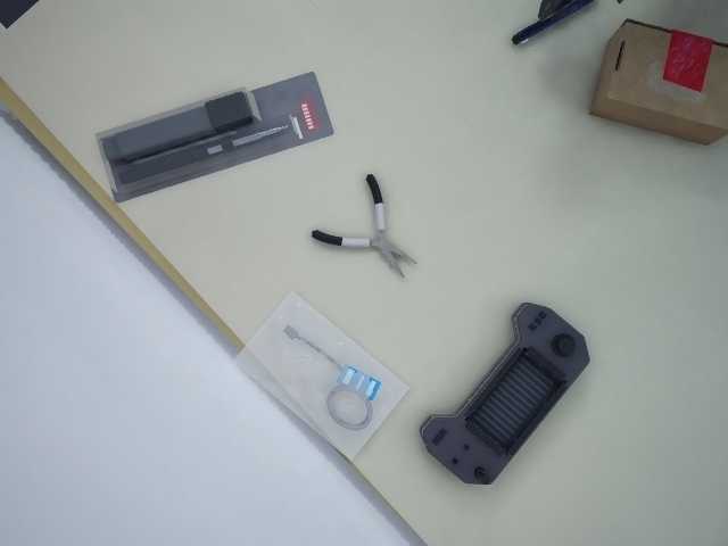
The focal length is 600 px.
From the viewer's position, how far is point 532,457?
706 millimetres

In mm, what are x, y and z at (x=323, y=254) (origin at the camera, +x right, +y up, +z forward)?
(-49, 23, 728)

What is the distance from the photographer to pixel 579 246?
2.387 feet

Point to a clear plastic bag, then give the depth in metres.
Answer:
(302, 364), 0.708 metres

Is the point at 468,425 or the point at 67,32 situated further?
the point at 67,32

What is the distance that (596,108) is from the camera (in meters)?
0.72

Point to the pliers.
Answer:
[340,240]

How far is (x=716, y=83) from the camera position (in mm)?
686

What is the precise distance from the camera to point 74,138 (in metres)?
0.74

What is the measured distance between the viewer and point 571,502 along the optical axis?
70.1cm

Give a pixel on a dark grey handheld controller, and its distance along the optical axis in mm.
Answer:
(453, 439), 676 mm

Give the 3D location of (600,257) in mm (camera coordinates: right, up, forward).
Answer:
(287, 19, 726)

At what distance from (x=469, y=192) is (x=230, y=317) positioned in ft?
1.08

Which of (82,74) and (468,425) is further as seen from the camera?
(82,74)

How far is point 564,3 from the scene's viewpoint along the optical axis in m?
0.68

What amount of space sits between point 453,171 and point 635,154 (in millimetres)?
226

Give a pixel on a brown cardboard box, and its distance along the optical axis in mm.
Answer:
(658, 59), 689 mm

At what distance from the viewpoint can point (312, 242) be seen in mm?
729

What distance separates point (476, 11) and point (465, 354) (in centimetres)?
43.0

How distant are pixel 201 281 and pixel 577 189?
0.47 m
